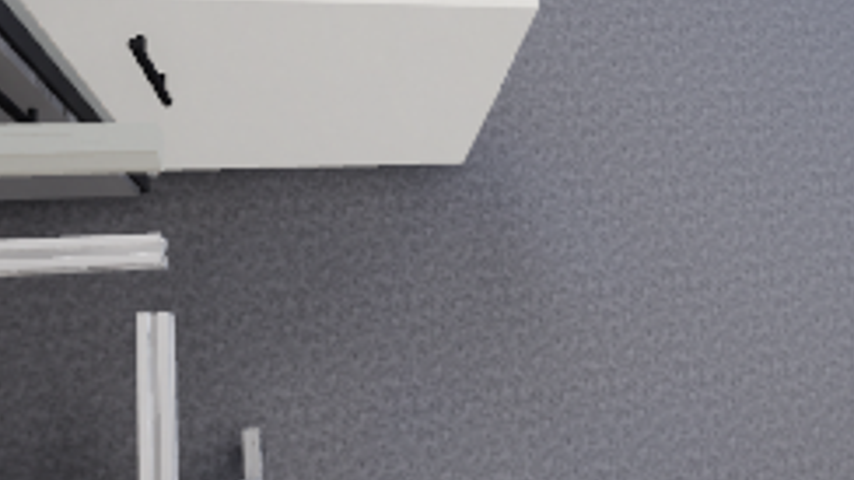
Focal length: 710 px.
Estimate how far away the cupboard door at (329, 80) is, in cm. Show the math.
Real size ≈ 45.6 cm
Opposite edges: (77, 72), (499, 86)
Size in the image = sqrt((499 - 77)^2 + (86 - 72)^2) = 422 px
Depth = focal length * real size / size in the image = 710 * 45.6 / 422 = 76.7 cm
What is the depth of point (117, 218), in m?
1.035
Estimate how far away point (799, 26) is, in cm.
135.6
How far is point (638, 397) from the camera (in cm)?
115.4
